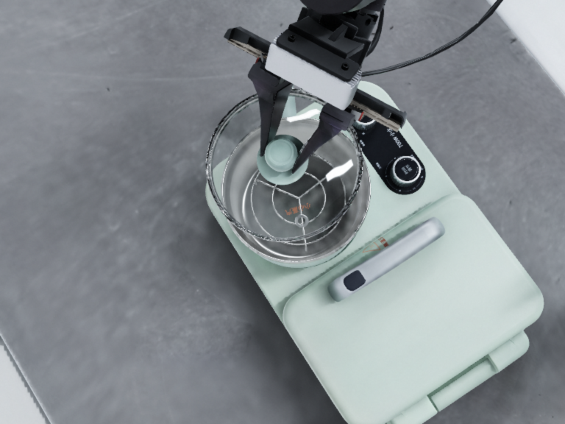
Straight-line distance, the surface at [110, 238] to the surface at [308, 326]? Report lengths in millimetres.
294 mm
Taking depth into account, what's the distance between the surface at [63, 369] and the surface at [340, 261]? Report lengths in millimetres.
373 mm
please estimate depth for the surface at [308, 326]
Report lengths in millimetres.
633 mm
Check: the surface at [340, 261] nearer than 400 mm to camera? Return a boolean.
false
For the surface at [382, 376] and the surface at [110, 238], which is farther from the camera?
the surface at [110, 238]
